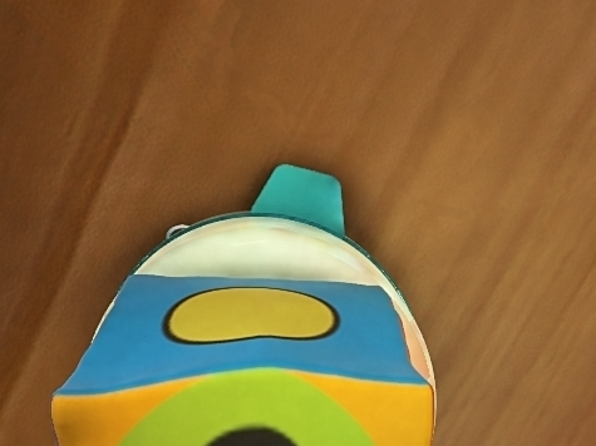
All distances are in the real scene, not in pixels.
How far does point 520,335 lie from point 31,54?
0.714 feet

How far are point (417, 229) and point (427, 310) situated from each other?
0.032 metres

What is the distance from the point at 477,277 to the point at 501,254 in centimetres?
1.3

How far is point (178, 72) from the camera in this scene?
0.309m

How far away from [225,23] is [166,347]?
0.169 m

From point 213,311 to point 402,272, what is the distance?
14.0 cm

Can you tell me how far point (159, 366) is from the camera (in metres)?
0.163

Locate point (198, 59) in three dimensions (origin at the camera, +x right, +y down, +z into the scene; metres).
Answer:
(-0.038, -0.062, 0.309)

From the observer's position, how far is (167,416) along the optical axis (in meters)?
0.152

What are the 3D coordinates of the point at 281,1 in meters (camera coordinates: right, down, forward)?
(-0.006, -0.083, 0.308)

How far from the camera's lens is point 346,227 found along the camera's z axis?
0.315m

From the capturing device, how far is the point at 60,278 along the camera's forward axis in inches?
12.27

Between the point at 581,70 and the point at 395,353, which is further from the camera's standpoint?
the point at 581,70

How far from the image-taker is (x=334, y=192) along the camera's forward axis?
300mm

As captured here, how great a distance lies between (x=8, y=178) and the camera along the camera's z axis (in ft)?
1.012

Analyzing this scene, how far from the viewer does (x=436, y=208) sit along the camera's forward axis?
1.036 feet

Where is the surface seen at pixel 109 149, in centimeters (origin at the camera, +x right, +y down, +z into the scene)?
(-7.2, -2.8, 30.9)

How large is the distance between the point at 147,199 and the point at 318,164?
0.221 feet

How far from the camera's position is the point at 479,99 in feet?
1.029
